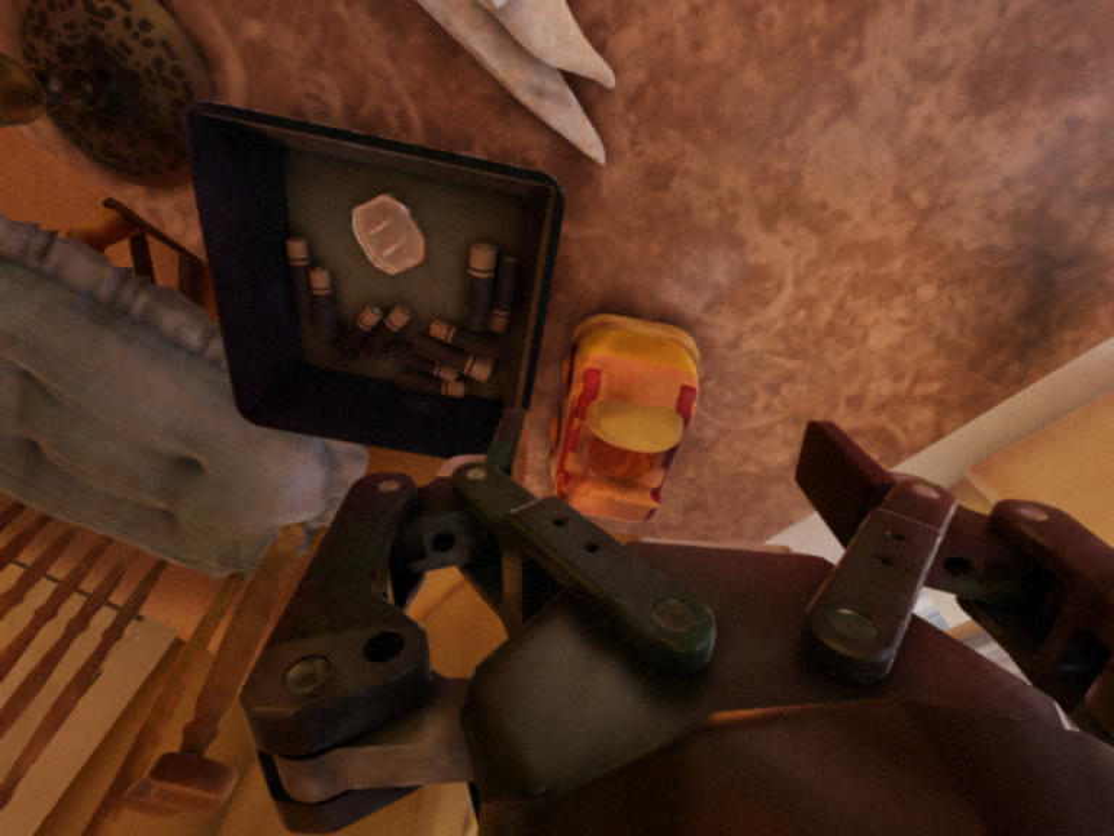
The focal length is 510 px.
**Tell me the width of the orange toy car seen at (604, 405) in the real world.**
8 cm

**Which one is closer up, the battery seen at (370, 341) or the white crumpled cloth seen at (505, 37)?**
the white crumpled cloth

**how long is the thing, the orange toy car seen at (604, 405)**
12 cm

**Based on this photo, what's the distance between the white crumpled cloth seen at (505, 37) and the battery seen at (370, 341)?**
18 cm

